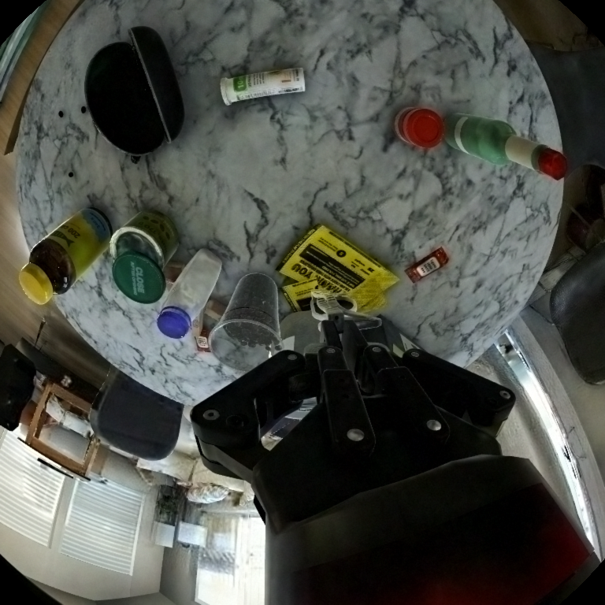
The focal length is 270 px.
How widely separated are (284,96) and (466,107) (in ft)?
0.74

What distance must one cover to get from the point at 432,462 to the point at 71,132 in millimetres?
504

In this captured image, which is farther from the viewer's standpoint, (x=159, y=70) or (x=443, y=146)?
(x=443, y=146)

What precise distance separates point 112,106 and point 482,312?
2.253 feet

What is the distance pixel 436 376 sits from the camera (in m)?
0.11

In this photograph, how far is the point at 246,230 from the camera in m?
0.36

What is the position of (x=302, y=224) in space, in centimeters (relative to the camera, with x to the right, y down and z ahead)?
(0.1, -10.4, 35.5)

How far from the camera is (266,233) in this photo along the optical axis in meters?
0.36

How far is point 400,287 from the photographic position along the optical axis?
42.2 centimetres

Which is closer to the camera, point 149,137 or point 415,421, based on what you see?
point 415,421

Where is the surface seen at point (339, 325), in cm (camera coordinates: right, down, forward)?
(2.3, 1.4, 16.7)

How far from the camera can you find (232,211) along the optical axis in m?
0.34

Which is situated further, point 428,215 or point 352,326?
point 428,215

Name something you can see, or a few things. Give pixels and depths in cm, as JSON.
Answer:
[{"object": "chair", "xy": [579, 307], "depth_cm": 85.2}, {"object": "clear plastic cup", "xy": [235, 348], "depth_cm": 37.6}, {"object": "white bottle", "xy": [201, 280], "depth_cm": 32.0}, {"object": "yellow capped bottle", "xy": [64, 265], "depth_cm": 24.7}, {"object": "black oval case", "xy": [149, 116], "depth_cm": 24.4}]

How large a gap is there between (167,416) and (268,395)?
54.70 inches

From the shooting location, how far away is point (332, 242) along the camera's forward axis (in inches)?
13.73

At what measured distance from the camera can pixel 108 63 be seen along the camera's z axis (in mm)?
178

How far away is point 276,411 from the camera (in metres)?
0.12
